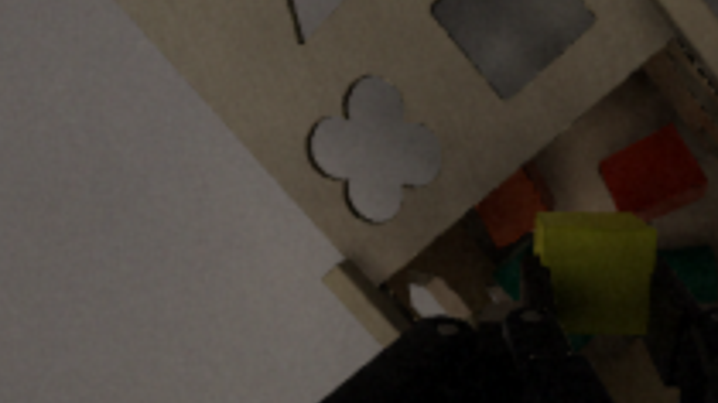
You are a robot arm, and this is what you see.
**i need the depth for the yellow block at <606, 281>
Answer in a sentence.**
The estimated depth of the yellow block at <606, 281> from the camera is 14 cm.

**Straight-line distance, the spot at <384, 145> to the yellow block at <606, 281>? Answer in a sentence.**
Measured in 3D, the distance from the spot at <384, 145> to the yellow block at <606, 281> is 20 cm.

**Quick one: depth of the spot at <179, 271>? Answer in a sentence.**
Judging by eye, the spot at <179, 271> is 40 cm from the camera.

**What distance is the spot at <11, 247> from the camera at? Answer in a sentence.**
The depth at the spot at <11, 247> is 45 cm.

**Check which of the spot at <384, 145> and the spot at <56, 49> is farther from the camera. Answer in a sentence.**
For the spot at <384, 145> versus the spot at <56, 49>, the deeper object is the spot at <56, 49>.

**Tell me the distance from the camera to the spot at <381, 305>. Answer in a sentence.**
The spot at <381, 305> appears at a camera distance of 19 cm.

